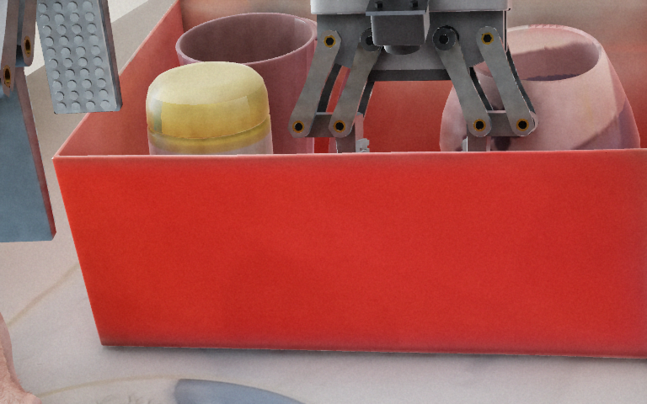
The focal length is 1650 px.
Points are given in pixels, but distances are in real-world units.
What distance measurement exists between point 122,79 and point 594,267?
0.263m

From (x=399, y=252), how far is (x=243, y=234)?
73 millimetres

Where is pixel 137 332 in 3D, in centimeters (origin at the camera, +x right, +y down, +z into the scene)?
(-9.1, 6.4, 80.6)

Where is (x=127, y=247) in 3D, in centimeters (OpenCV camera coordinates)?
(-9.2, 2.2, 77.9)

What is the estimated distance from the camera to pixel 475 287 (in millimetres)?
758

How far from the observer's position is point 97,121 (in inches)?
31.85

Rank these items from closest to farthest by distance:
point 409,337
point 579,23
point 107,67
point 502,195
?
point 107,67 → point 502,195 → point 409,337 → point 579,23

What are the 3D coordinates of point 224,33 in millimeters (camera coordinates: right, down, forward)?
(-55, -94, 915)

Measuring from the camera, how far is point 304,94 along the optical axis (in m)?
0.792

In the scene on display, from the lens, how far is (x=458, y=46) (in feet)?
2.544

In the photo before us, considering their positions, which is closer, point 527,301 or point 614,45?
point 527,301

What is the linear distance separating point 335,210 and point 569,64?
0.200 metres

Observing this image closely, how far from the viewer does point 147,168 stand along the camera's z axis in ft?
2.468

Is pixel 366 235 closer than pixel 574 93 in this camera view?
Yes

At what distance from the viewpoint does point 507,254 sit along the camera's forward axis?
29.39 inches

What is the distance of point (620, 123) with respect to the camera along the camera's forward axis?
82.3cm

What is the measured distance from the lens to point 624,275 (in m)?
0.741

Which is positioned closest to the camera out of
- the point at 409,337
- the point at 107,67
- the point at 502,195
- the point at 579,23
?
the point at 107,67

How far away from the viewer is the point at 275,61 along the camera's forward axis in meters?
0.852

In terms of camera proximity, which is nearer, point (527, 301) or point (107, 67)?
point (107, 67)

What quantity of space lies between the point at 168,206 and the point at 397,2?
0.462 ft

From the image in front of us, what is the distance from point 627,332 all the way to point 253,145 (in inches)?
7.94
